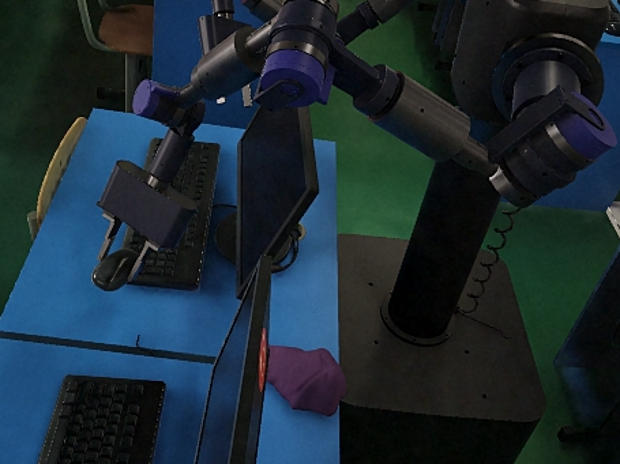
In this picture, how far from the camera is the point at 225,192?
Roughly 1.68 meters
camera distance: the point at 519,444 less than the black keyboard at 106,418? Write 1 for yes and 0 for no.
0
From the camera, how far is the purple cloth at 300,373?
Roughly 1.29 meters
